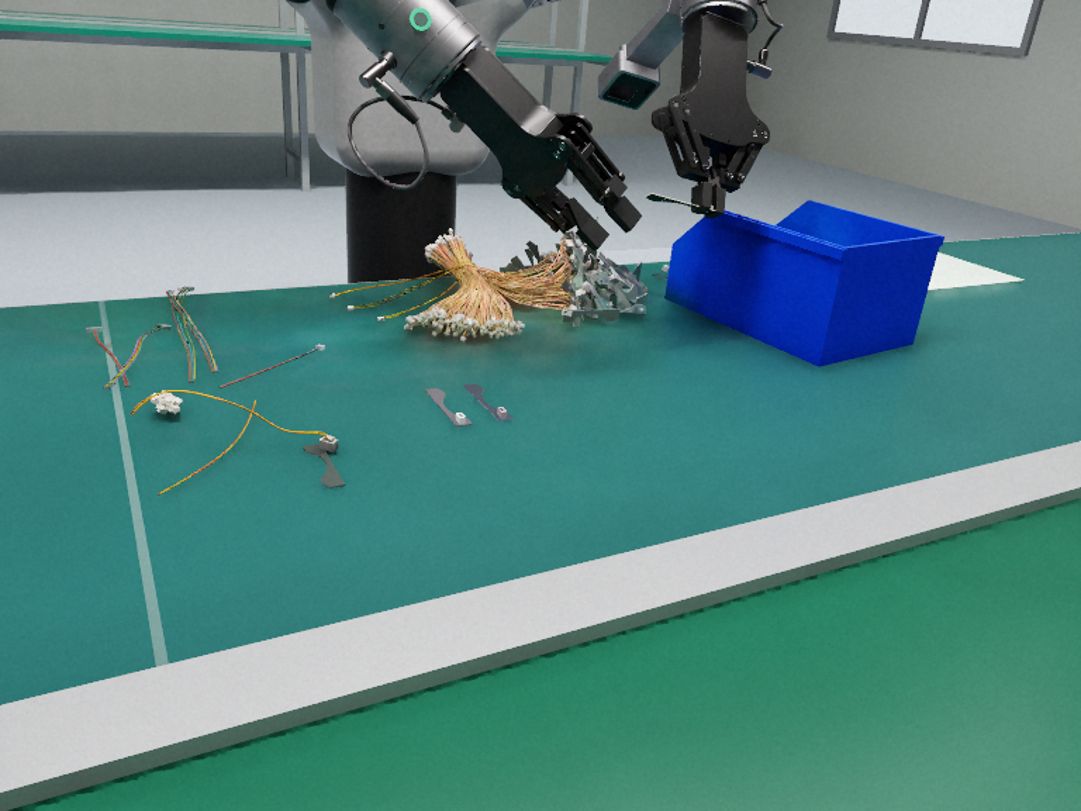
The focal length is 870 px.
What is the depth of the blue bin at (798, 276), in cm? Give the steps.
Actual size: about 21.6 cm
Edges: (672, 245), (921, 312)
Size in the image = sqrt((921 - 672)^2 + (312 - 245)^2) = 258 px
Depth = focal length * actual size / size in the image = 870 * 21.6 / 258 = 72.8 cm
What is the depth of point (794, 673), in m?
0.352
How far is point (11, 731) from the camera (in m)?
0.286
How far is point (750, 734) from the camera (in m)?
0.321
